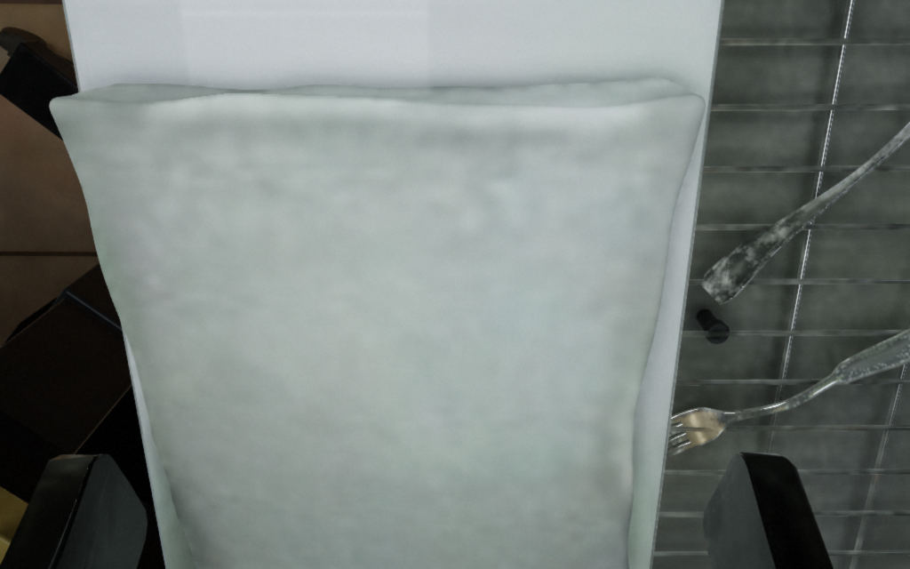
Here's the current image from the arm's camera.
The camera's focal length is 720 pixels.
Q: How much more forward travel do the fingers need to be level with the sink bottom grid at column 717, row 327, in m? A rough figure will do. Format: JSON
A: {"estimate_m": 0.17}
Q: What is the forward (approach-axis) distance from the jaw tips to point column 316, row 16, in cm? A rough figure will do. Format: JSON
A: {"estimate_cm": 3}
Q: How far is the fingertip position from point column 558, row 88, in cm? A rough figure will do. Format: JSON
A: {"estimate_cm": 5}
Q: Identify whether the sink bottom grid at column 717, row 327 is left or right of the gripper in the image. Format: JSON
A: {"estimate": "right"}
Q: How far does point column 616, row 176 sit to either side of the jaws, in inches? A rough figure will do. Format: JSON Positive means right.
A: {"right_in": 1}
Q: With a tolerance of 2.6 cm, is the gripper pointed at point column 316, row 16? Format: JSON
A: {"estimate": false}
